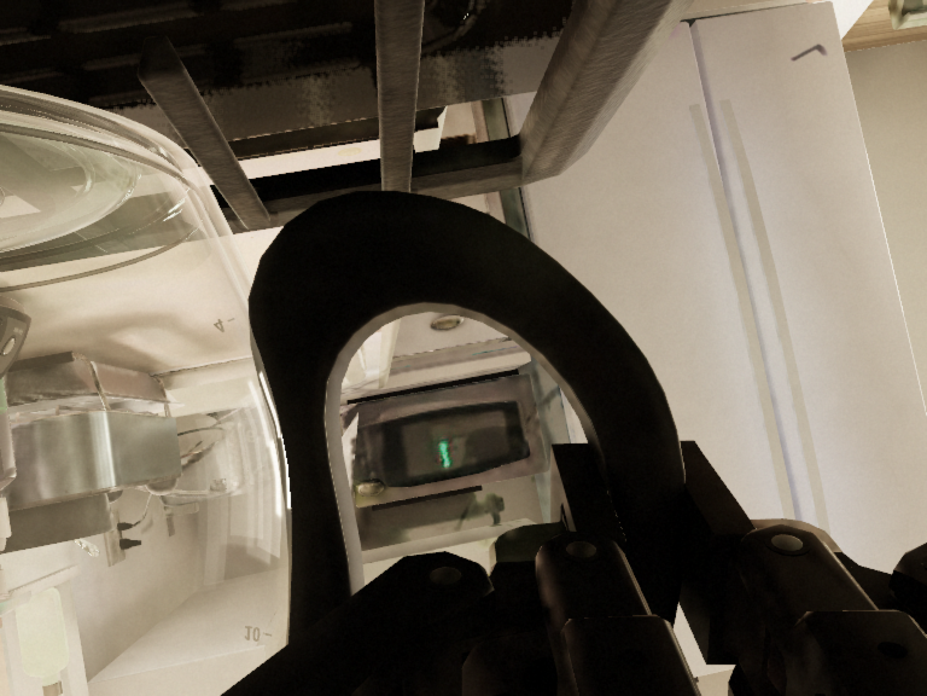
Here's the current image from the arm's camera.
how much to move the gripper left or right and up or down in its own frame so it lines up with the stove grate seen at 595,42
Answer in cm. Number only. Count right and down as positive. (0.4, -8.1)
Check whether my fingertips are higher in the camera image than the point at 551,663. yes
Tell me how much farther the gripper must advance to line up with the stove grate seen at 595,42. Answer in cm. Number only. 7.8
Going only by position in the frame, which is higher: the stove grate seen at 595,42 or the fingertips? the stove grate seen at 595,42
